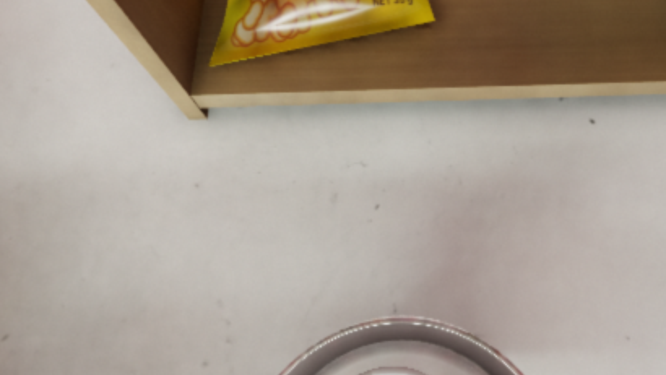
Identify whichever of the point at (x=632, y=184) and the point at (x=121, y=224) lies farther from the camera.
the point at (x=121, y=224)
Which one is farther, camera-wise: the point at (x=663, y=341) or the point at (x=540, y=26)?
the point at (x=540, y=26)
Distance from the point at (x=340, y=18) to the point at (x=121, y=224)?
171 millimetres
